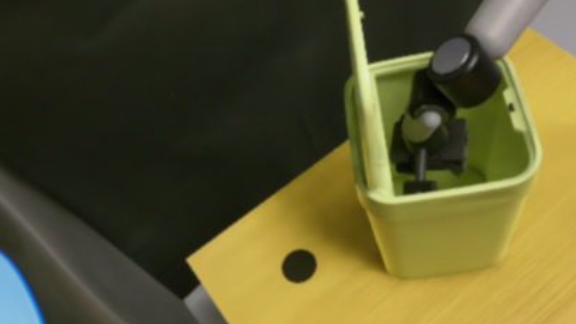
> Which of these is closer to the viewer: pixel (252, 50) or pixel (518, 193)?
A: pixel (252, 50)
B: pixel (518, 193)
B
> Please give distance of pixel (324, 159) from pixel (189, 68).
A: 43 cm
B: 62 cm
A
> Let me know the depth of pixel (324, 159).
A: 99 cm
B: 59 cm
A
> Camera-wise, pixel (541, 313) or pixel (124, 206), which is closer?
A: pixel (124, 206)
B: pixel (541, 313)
B
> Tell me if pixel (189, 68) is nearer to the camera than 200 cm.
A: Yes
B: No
A
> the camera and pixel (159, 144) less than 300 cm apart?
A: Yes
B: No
A
